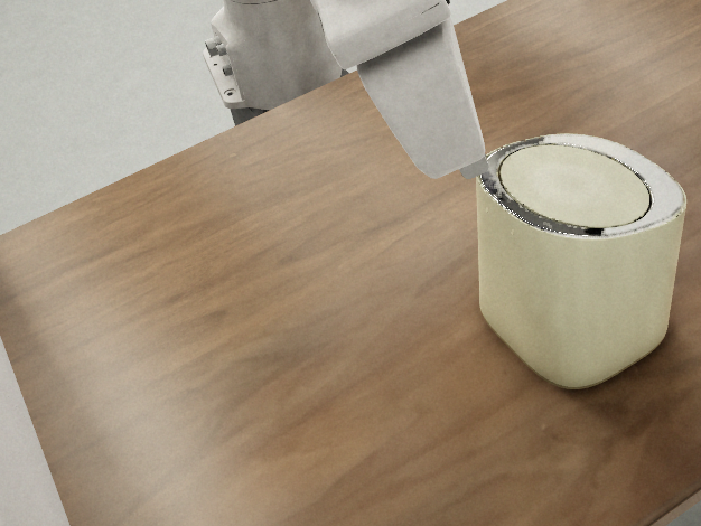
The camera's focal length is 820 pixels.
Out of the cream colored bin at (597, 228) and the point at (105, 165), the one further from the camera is the point at (105, 165).
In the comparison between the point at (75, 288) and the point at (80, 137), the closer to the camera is the point at (75, 288).
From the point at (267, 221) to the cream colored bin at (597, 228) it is 0.369 m.
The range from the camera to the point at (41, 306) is 0.763 m.
